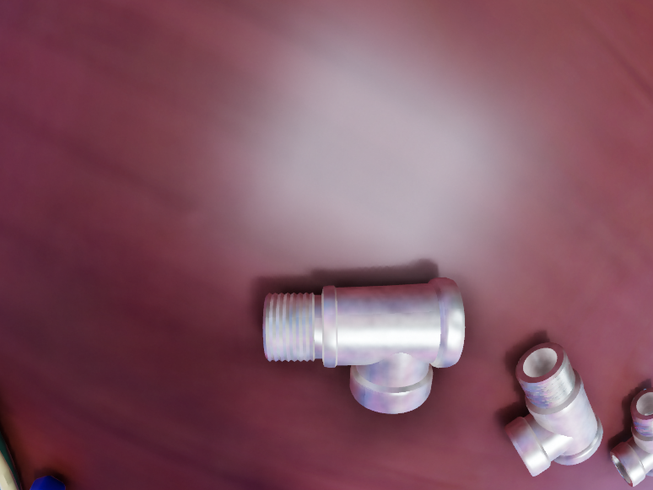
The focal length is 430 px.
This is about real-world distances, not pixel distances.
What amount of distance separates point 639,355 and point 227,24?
0.206 meters

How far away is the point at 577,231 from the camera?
0.421 feet

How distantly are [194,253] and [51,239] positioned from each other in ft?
0.158

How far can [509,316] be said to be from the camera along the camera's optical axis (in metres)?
0.137

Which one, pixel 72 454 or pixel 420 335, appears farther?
pixel 72 454

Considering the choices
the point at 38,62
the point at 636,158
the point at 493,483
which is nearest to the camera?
the point at 38,62

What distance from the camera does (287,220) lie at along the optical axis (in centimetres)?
11.9

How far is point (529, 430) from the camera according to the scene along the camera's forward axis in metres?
0.137

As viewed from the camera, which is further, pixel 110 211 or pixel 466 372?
pixel 466 372

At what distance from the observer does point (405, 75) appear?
108mm

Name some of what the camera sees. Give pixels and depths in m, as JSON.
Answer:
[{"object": "silver pipe fitting", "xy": [369, 336], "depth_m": 0.108}]

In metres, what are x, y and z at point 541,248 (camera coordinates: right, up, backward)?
(0.071, -0.001, -0.129)

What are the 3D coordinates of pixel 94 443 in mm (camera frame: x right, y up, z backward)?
(-94, -83, -144)

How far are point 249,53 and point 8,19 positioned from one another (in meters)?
0.078

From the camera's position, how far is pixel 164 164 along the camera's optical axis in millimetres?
111

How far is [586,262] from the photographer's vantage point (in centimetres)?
13.3

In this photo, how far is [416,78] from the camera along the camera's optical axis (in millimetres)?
109

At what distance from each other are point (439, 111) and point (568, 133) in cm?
4.5
